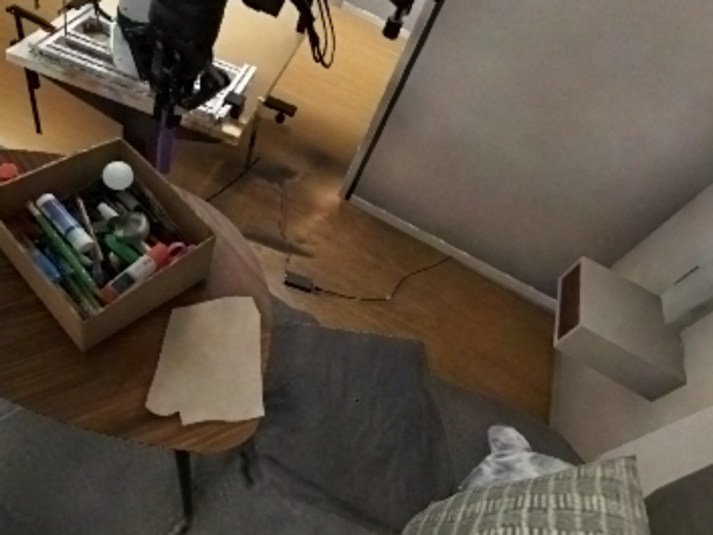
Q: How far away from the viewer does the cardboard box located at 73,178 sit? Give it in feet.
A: 2.2 feet
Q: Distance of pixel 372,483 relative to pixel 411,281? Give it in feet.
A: 3.7 feet
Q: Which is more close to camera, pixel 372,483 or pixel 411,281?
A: pixel 372,483
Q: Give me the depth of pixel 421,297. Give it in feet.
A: 6.9 feet
